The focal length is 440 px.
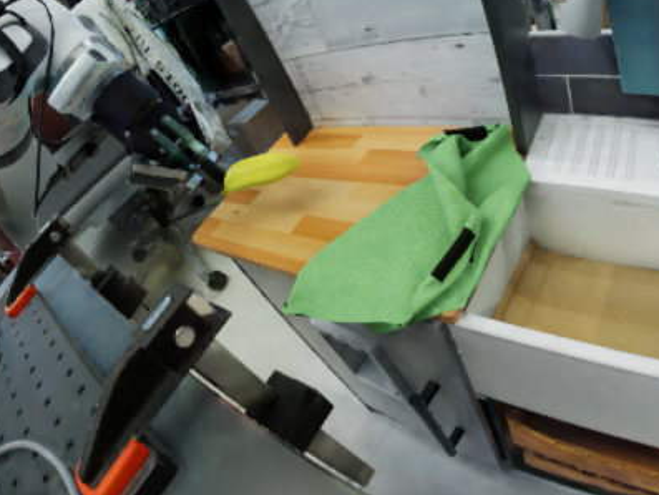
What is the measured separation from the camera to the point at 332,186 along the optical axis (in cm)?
51.6

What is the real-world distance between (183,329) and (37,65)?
36.0cm

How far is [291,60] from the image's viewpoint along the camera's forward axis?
564 mm

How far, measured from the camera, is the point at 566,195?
14.55 inches

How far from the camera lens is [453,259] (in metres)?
0.34

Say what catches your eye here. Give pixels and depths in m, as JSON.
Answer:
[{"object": "yellow banana", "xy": [271, 173], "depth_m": 0.458}, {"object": "green towel", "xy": [485, 178], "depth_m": 0.407}, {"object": "grey cable", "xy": [72, 487], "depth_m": 0.158}]

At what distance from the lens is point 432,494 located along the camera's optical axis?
0.73 meters

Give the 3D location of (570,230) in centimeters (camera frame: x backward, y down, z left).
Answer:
(-39.9, -1.6, -24.5)

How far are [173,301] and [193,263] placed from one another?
131.4 cm

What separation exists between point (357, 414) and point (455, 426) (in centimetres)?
38.7

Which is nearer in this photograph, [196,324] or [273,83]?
[196,324]

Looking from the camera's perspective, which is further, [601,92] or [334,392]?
[334,392]

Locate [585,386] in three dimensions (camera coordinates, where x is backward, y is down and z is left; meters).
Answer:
(-0.290, 0.110, -0.199)

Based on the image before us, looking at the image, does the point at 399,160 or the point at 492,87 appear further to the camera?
the point at 399,160

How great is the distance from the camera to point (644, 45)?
0.28 m

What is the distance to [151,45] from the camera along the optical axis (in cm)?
112.9

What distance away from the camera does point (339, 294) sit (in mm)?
396

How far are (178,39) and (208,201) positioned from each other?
85.0 centimetres
